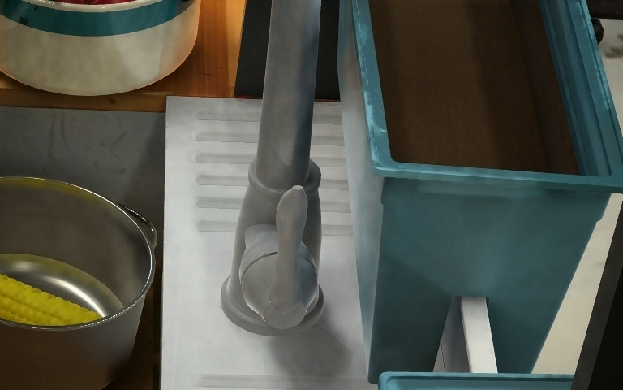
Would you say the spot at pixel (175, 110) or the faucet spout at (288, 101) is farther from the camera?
the spot at pixel (175, 110)

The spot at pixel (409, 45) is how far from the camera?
38.2 inches

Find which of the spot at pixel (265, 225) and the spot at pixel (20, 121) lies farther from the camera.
the spot at pixel (20, 121)

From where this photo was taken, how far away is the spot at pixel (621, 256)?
13.8 inches

